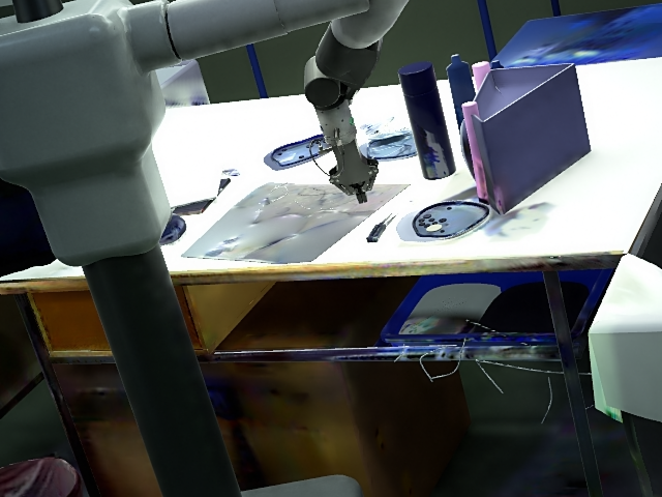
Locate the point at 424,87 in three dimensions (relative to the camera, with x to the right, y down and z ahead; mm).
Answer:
(172, -296, 2523)

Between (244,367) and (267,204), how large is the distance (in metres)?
0.321

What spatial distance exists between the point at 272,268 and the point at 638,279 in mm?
712

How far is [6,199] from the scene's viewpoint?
2857mm

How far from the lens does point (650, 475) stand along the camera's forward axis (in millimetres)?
1940

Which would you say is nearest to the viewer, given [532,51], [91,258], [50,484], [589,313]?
[91,258]

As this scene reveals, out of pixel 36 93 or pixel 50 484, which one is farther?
pixel 50 484

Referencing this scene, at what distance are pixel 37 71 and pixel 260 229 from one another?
69.9 centimetres

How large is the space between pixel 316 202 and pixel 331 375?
332 millimetres

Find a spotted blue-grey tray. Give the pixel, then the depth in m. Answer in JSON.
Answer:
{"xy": [458, 217], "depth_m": 2.395}

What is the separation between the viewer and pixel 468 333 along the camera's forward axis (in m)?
2.406

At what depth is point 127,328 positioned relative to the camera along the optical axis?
2.191 m

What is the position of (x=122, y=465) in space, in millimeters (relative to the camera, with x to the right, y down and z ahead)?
(-447, 464, 2942)

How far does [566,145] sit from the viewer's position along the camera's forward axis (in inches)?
97.40

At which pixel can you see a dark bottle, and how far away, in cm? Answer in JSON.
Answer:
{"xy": [424, 109], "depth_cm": 253.8}

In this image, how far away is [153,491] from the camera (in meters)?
2.938

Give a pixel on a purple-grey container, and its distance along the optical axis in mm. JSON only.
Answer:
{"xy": [510, 126], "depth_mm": 2352}

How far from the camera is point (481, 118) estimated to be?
2.416m

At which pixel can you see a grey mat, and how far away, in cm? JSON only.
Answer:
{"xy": [289, 221], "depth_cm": 258.6}

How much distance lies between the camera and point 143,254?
7.090ft

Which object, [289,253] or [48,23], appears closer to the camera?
[48,23]
